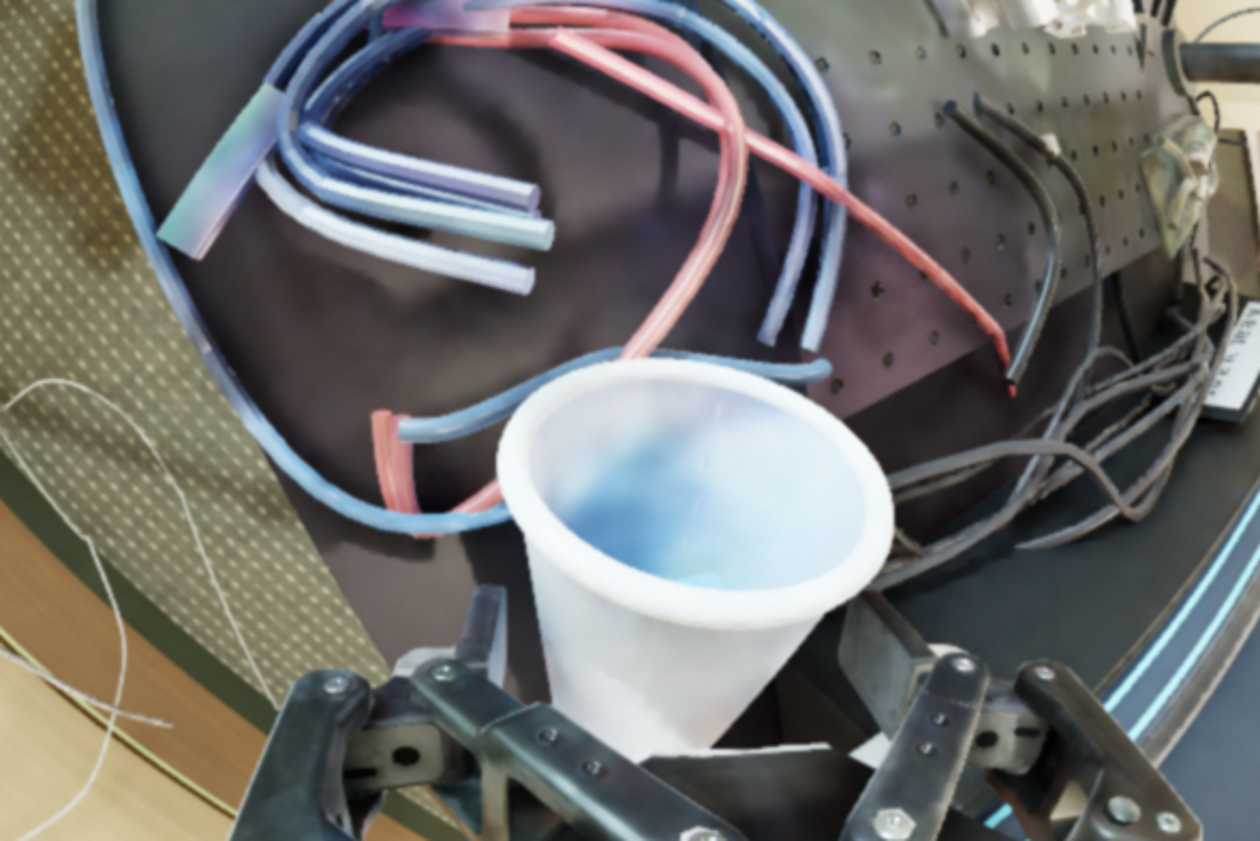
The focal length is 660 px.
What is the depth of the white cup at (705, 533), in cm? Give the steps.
Physical size ≈ 8.9 cm
Edges: (663, 359), (747, 706)
Size in pixels = √((747 - 663)² + (706 - 359)²) = 357 px
Distance = focal length · physical size / size in pixels = 660 · 8.9 / 357 = 16.5 cm
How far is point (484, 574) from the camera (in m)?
0.200
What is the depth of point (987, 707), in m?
0.104
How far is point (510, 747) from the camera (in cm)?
8.6
